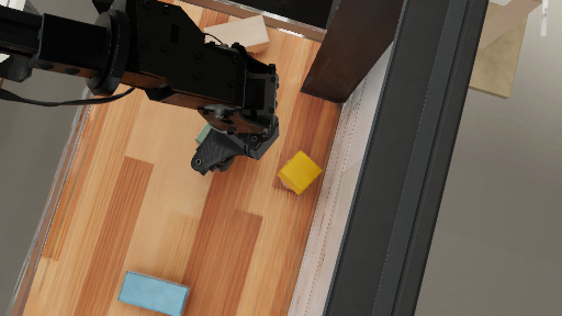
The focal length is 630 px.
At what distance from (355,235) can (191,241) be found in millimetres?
377

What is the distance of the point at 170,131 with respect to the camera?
647mm

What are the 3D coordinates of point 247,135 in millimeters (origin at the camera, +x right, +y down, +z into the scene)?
(-25, -16, 465)

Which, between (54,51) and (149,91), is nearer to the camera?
(54,51)

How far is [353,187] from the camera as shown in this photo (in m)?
0.448

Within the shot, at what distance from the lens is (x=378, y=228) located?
281 mm

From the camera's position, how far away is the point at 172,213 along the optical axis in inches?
25.01

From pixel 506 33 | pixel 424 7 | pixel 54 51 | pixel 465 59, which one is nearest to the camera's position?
pixel 465 59

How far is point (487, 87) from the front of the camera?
4.035 feet

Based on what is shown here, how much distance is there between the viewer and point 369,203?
0.282 metres

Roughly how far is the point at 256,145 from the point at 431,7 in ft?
0.650

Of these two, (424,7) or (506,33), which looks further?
(506,33)

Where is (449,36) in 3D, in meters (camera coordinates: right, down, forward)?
(0.074, -0.053, 0.278)

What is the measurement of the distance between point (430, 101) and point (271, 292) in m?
0.394

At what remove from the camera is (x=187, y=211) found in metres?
0.637

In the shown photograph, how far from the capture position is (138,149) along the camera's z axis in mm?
642

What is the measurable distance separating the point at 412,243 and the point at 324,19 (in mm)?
895
